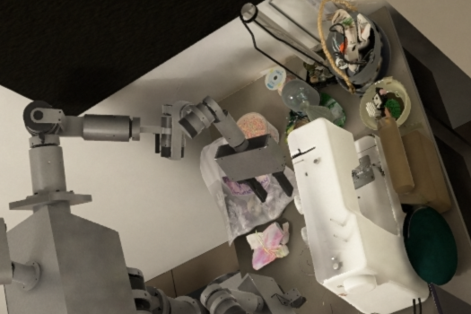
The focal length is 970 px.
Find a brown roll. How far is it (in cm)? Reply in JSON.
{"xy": [396, 165], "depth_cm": 213.0}
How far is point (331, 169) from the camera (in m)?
2.039
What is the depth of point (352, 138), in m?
2.168
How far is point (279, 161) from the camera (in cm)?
222.8
